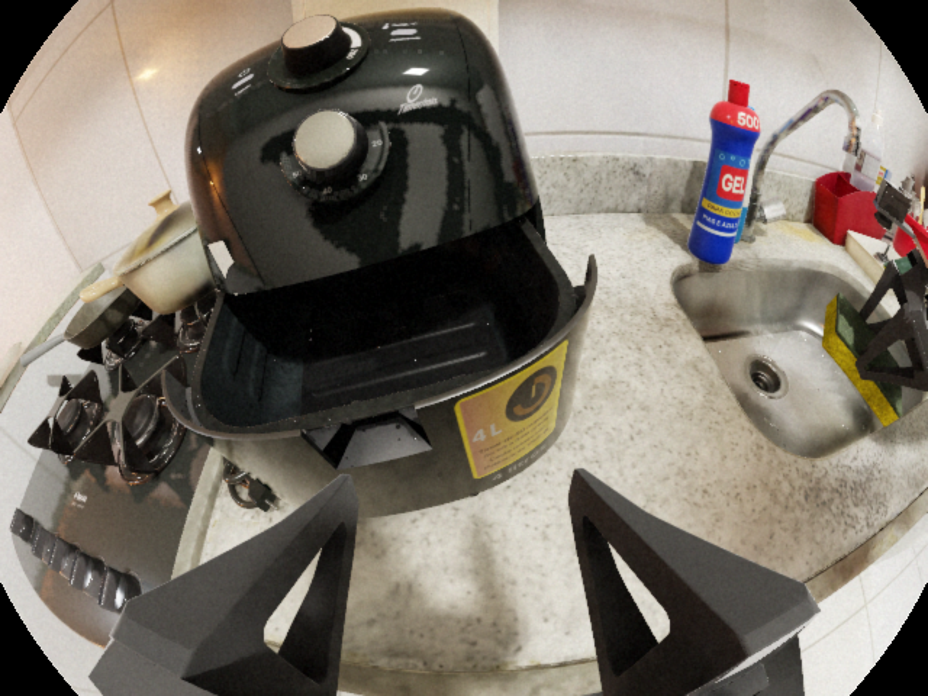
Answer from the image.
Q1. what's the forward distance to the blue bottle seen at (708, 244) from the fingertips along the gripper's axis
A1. 11.9 inches

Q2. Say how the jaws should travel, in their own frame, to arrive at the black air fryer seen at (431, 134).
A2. left: 0.6 inches; up: 4.6 inches; forward: 4.5 inches

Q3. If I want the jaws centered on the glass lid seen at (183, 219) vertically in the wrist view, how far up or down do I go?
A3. up: 3.7 inches

